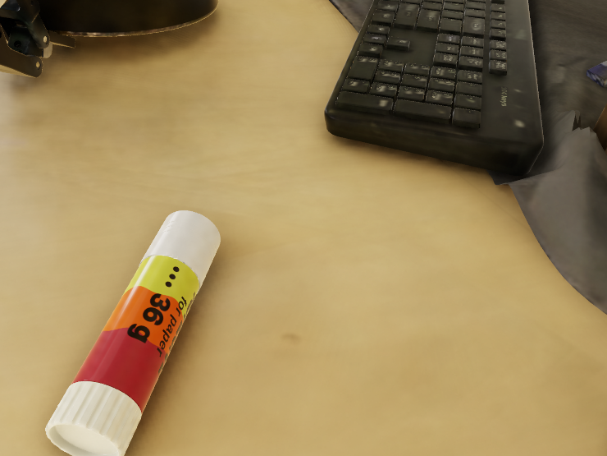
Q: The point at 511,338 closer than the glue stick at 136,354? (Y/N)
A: N.
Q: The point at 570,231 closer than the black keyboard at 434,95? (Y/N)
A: Y.
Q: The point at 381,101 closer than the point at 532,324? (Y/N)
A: N.
